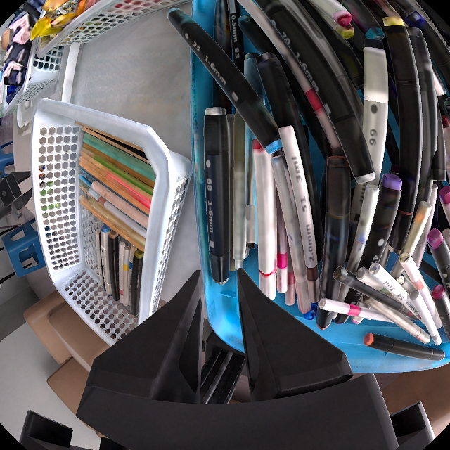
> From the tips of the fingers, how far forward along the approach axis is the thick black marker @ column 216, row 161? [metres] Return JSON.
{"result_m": 0.063}
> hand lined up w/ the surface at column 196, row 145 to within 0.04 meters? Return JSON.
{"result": false}
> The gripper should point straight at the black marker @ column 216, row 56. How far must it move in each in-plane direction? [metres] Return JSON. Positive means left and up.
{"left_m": 0.001, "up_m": 0.125}
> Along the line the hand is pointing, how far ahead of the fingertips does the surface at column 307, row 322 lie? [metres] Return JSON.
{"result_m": 0.027}
